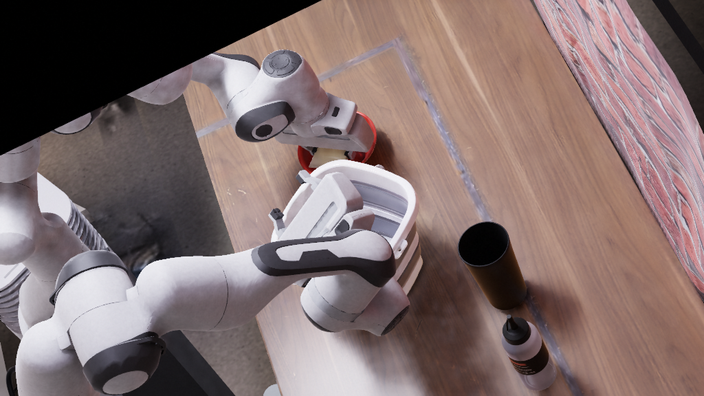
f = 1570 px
What depth does the camera see the squeeze bottle at (536,366) at? I need it in m.

around 2.60 m

What distance separates the black cup at (504,287) from the squeeze bottle at (536,366)? I need it in m.

around 0.17 m

farther from camera: the black cup at (504,287) than point (45,353)?

yes

